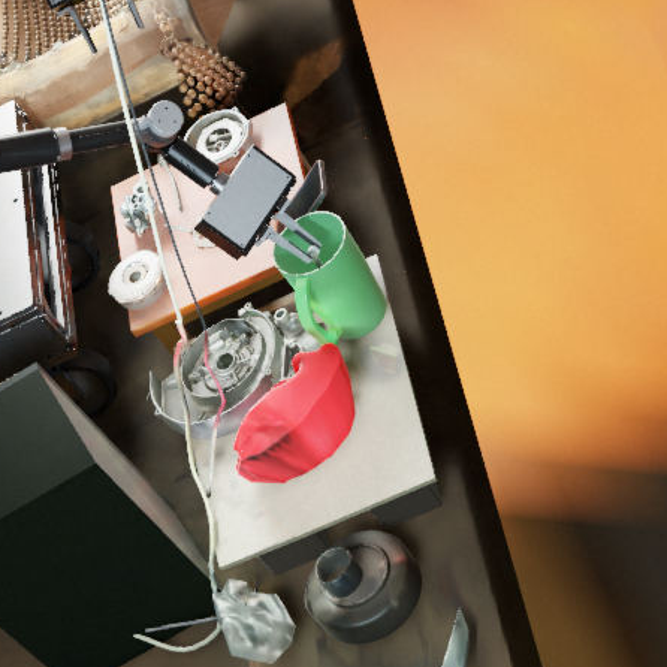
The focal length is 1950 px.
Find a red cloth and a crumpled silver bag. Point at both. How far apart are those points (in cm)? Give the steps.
Red cloth: at (290, 419), depth ~ 290.1 cm
Crumpled silver bag: at (256, 636), depth ~ 291.4 cm
Gap in the image plane ~ 32.9 cm
Depth gap = 291.4 - 290.1 = 1.3 cm
Total distance = sqrt(gap in the image plane**2 + depth gap**2) = sqrt(32.9**2 + 1.3**2) = 32.9 cm
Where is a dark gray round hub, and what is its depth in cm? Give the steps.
Location: (340, 598)
Opposite edges: (323, 628), (405, 545)
Apparent size = sqrt((405 - 323)**2 + (628 - 545)**2) = 117 px
True size ~ 17.3 cm
Distance from the camera = focal length * true size / apparent size = 1950 * 17.3 / 117 = 288.3 cm
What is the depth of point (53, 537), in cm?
282.6
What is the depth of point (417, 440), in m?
2.924
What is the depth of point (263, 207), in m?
2.952
